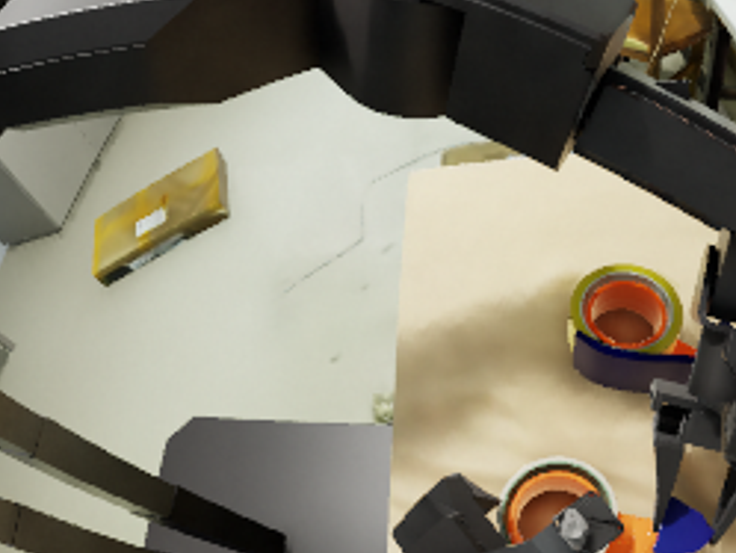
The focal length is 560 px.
[request] Depth-wise, which is further back, the yellow carton @ <187, 190> or the point at <397, 243>?
[reply] yellow carton @ <187, 190>
[request] Which one is less deep in the scene, the point at <69, 104> or the point at <356, 152>?
[reply] point at <69, 104>
[request] Which one is more in the foreground, the point at <234, 48> or the point at <373, 238>?
[reply] point at <234, 48>
[request] What's the distance from my viewpoint to the point at <373, 246>, in m? Just the number.
[reply] 1.63
